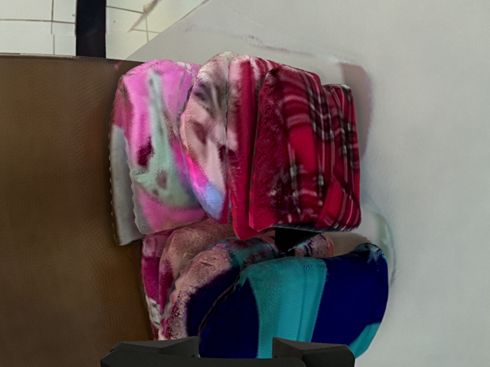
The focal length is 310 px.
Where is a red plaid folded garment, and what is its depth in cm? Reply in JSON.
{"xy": [296, 131], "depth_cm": 21.6}
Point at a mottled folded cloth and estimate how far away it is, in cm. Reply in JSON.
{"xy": [208, 123], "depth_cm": 22.9}
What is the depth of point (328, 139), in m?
0.25
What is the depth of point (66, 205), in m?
0.25
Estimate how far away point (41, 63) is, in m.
0.24
